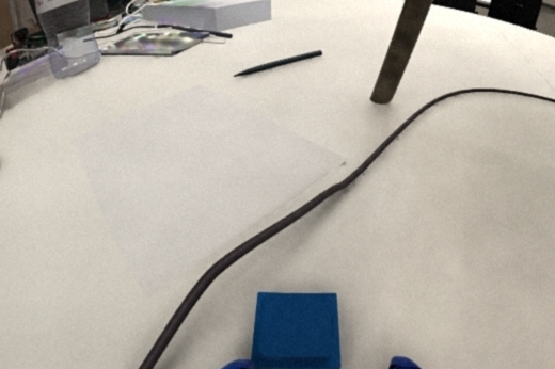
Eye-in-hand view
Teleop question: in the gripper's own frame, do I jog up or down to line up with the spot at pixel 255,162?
Up
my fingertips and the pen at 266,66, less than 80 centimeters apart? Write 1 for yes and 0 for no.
1
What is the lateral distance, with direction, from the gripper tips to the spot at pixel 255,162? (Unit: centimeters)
2.9 centimeters to the left
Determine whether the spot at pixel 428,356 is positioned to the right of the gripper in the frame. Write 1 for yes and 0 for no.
1
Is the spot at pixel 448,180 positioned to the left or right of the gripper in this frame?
Right
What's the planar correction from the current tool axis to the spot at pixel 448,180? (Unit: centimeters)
10.7 centimeters to the right / 5.3 centimeters up
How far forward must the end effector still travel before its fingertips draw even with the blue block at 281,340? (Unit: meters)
0.008 meters
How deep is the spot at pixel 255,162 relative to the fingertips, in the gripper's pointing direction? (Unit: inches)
5.0 inches
